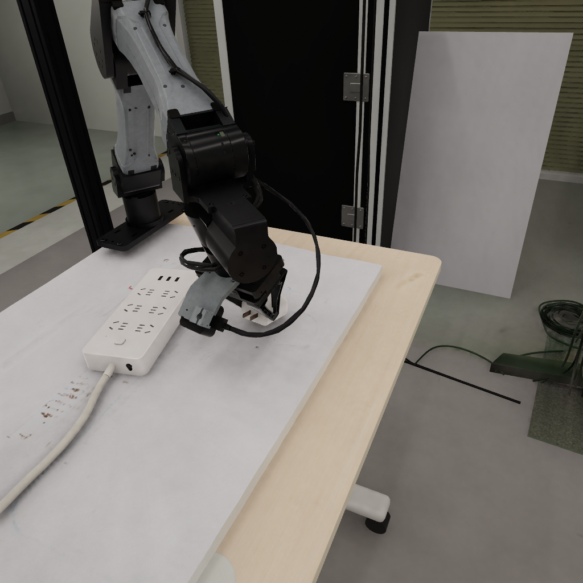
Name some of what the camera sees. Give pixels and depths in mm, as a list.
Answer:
- white power strip cord [26,479]: 503 mm

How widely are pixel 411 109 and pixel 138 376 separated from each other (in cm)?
154.5

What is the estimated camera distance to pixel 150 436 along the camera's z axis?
0.556 meters

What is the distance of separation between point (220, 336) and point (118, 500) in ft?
0.865

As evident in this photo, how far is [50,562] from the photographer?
1.449 ft

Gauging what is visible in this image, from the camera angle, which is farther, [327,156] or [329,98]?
[327,156]

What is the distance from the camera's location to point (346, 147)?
170.1 centimetres

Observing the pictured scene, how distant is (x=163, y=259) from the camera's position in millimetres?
890

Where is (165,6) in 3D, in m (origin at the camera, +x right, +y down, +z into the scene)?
(-0.150, -0.340, 0.594)

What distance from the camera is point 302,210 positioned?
191.2 centimetres

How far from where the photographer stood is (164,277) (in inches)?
30.69

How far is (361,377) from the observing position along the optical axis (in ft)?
2.114

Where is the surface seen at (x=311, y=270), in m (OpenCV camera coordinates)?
(0.034, -0.036, 0.838)

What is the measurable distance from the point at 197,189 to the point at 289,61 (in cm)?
127.6

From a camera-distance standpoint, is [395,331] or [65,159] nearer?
[395,331]

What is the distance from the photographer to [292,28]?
5.156 ft

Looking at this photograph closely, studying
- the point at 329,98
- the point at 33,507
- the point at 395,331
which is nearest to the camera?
the point at 33,507

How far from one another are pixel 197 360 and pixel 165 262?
0.927ft
